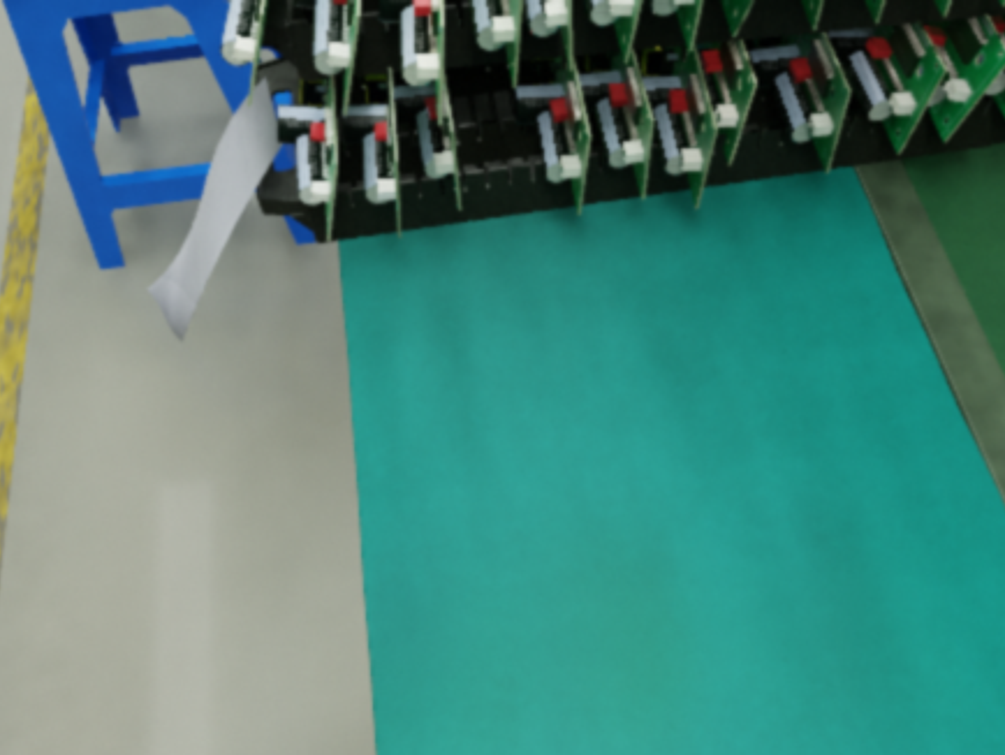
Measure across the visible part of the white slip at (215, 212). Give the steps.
Physical size: about 13.7 cm
Endpoints: (164, 316), (271, 102)
Apparent size = sqrt((271 - 164)^2 + (316 - 102)^2) = 239 px
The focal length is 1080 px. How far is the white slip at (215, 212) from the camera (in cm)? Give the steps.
Distance from the camera = focal length * physical size / apparent size = 1080 * 13.7 / 239 = 61.9 cm
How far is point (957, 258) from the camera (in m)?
0.60
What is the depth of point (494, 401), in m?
0.56
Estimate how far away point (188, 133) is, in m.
1.72
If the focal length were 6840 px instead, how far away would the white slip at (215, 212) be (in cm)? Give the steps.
Distance from the camera = focal length * physical size / apparent size = 6840 * 13.7 / 239 = 392.1 cm
